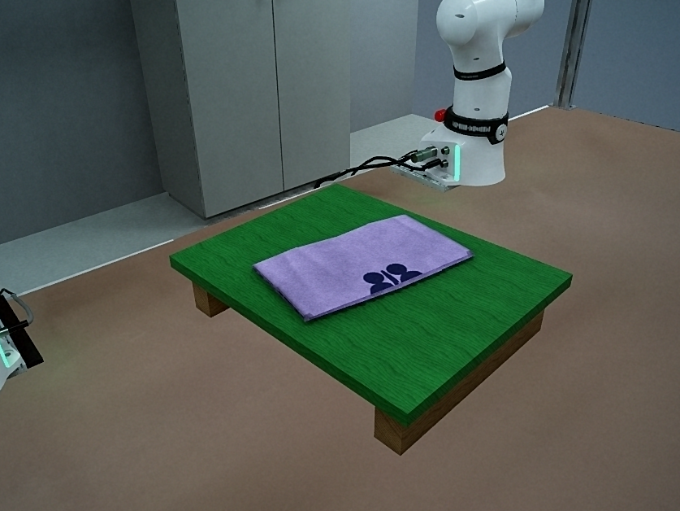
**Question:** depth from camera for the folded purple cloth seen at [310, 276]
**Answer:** 79 cm

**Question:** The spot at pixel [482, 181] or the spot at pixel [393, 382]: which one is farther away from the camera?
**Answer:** The spot at pixel [482, 181]

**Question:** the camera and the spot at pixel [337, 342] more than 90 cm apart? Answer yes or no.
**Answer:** No

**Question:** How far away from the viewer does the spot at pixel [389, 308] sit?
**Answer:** 75 cm

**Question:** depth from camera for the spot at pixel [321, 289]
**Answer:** 76 cm

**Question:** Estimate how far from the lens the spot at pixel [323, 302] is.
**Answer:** 74 cm

